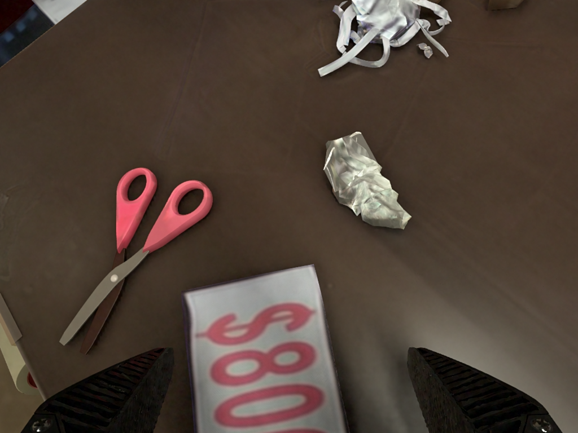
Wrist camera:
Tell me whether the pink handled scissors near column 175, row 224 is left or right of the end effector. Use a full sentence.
To center on the pink handled scissors near column 175, row 224, the arm must translate left.
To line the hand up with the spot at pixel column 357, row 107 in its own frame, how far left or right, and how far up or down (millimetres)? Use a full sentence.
To line the gripper up with the spot at pixel column 357, row 107 in its own frame, it should move 47 mm to the right and 86 mm up.
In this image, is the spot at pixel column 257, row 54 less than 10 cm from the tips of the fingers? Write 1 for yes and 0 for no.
0
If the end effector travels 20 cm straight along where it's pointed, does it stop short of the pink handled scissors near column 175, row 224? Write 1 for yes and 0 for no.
0
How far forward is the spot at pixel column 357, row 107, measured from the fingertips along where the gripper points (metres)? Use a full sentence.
Only counting the approach direction, the spot at pixel column 357, row 107 is forward of the fingertip plane by 0.148 m.
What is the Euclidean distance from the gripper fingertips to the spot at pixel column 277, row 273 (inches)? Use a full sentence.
The Euclidean distance from the gripper fingertips to the spot at pixel column 277, row 273 is 3.1 in.
